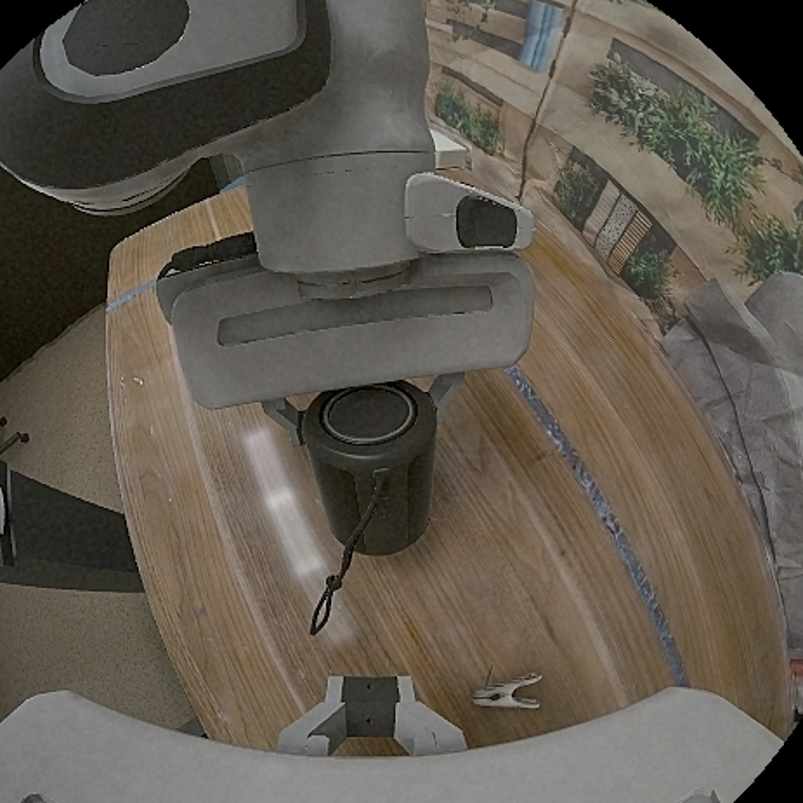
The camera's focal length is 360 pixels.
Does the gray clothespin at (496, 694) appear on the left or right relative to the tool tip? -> The gray clothespin at (496, 694) lies to the gripper's right.
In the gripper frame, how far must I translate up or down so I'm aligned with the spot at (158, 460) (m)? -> The up/down move of the end effector in its own frame that lines it up with the spot at (158, 460) is 0.067 m up.
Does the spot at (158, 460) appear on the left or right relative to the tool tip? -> The spot at (158, 460) lies to the gripper's left.
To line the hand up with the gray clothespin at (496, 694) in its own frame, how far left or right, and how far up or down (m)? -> To line the gripper up with the gray clothespin at (496, 694) in its own frame, it should move 0.116 m right and 0.138 m down.
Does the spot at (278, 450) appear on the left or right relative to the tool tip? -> The spot at (278, 450) lies to the gripper's left.
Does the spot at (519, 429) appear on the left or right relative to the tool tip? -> The spot at (519, 429) lies to the gripper's right.
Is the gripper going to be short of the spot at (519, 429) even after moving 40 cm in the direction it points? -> no
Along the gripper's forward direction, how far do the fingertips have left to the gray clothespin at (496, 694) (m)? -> The gray clothespin at (496, 694) lies ahead of the gripper tips, along the gripper axis, by 0.138 m.
